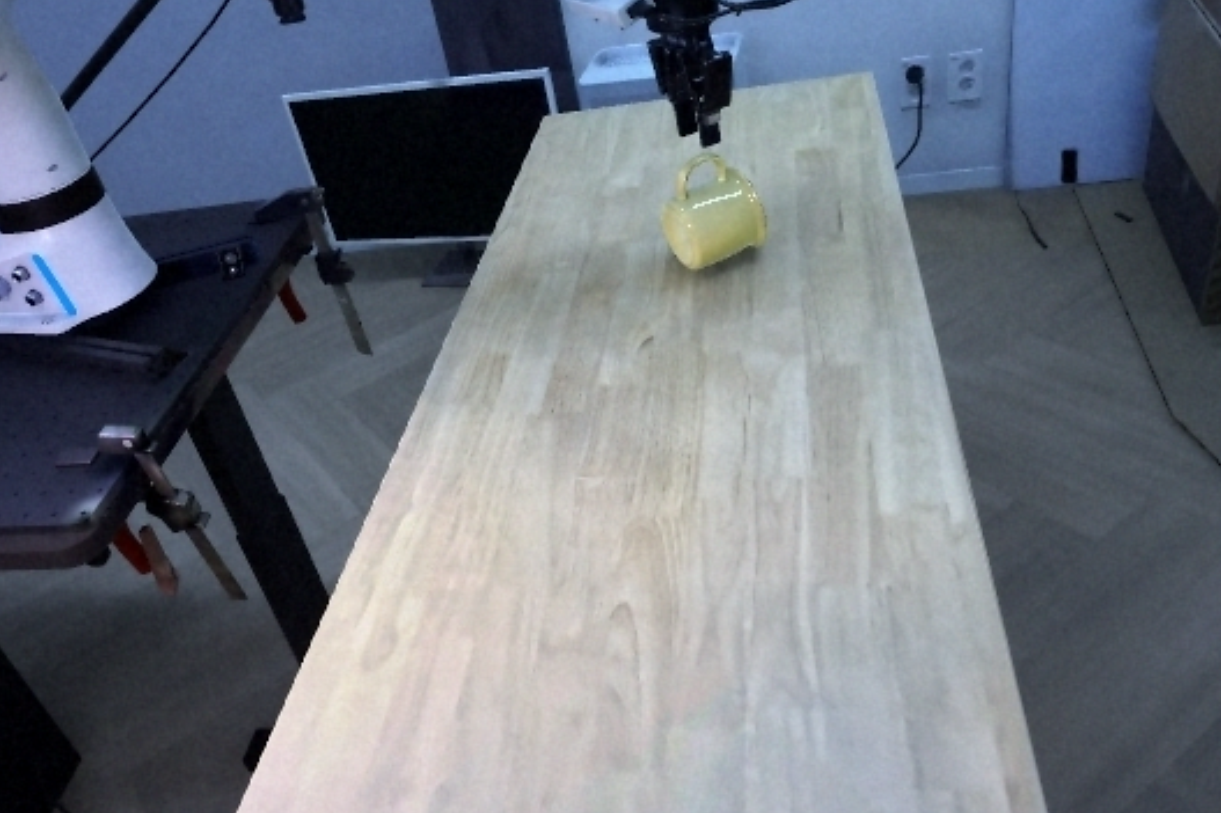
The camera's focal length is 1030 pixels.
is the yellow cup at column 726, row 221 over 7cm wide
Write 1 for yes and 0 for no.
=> 1
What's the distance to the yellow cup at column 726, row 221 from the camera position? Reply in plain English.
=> The yellow cup at column 726, row 221 appears at a camera distance of 111.8cm.
